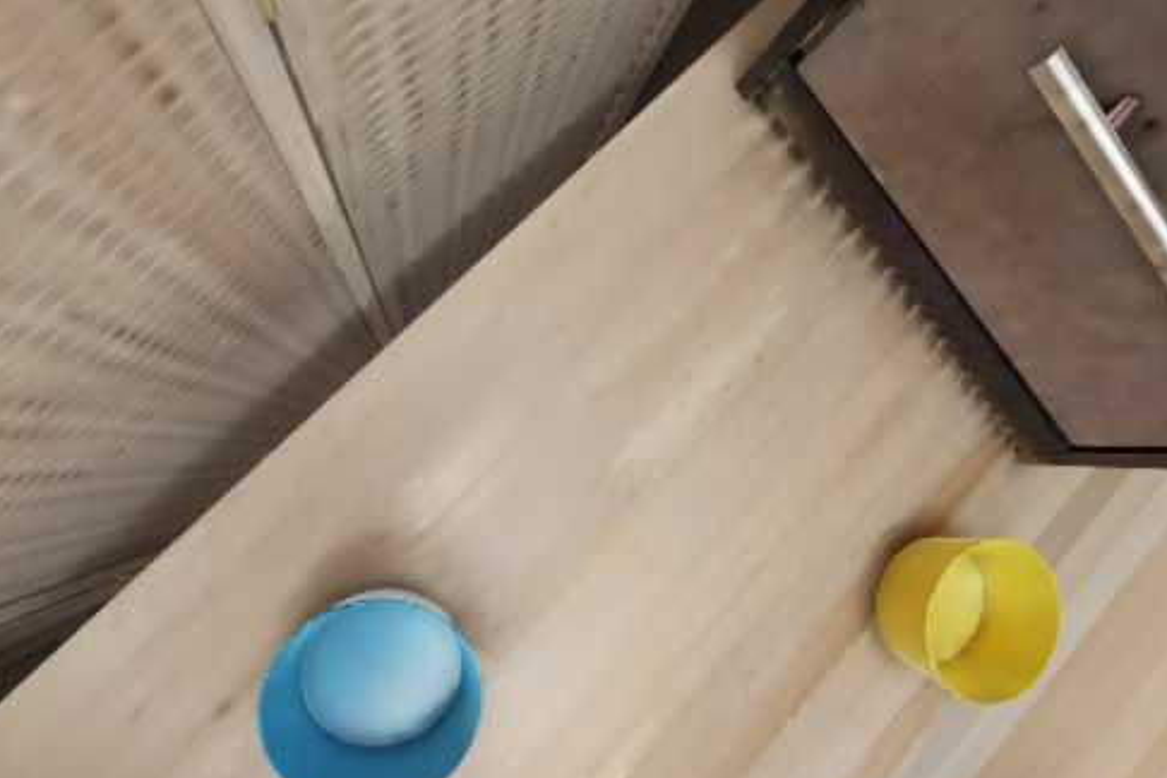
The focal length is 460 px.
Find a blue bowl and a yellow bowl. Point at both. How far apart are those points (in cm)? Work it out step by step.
Blue bowl: at (342, 731), depth ~ 28.2 cm
Yellow bowl: at (1009, 637), depth ~ 34.6 cm
Gap across the image ~ 48.3 cm
Depth gap = 34.6 - 28.2 = 6.4 cm
Total distance = sqrt(gap across the image**2 + depth gap**2) = sqrt(48.3**2 + 6.4**2) = 48.7 cm
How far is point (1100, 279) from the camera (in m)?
0.255
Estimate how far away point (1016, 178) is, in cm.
25.0
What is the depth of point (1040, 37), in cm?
20.9
